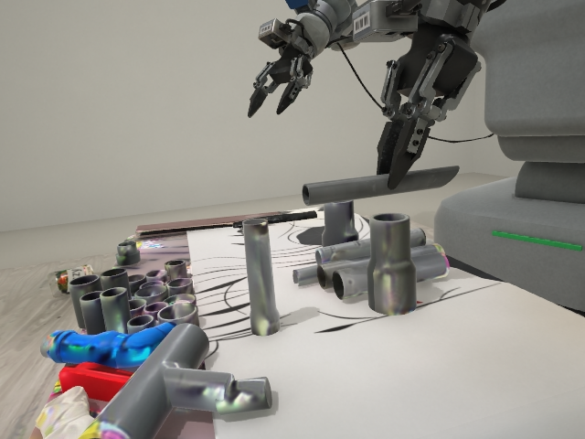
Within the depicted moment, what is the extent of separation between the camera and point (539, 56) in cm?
67.4

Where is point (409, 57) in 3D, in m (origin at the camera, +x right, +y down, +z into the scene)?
(0.108, -0.150, 0.374)

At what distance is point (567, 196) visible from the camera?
0.809 metres

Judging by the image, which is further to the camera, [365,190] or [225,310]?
[225,310]

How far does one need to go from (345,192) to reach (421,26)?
156mm

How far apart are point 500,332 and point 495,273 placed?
595mm

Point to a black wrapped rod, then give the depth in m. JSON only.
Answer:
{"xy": [270, 219], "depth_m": 0.702}

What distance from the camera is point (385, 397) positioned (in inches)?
9.82

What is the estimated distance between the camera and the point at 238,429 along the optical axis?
232 millimetres

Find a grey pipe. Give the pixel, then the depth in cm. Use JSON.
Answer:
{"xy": [415, 184], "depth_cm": 36.8}

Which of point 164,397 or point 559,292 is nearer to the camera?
point 164,397

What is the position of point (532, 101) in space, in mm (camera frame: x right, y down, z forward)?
(413, -204, 696)

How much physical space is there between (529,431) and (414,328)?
11.3cm

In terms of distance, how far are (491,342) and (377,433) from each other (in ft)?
0.424

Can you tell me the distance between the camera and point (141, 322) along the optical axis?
0.344 metres

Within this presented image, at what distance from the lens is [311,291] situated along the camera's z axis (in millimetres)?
412

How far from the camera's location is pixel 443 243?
94.6 centimetres

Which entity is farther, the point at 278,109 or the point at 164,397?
the point at 278,109

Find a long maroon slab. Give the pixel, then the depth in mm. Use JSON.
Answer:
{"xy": [140, 232], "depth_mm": 666}

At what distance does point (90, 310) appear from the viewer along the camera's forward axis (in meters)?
0.344
